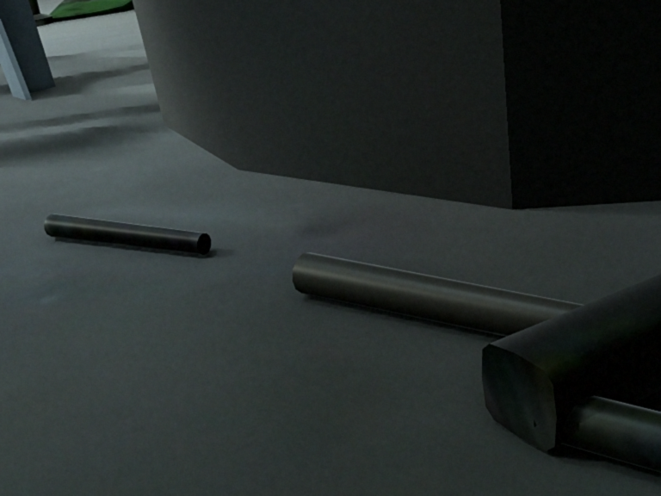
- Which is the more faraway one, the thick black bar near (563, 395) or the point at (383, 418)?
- the point at (383, 418)
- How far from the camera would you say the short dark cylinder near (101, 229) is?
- 419 millimetres
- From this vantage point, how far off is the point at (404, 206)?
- 425 millimetres
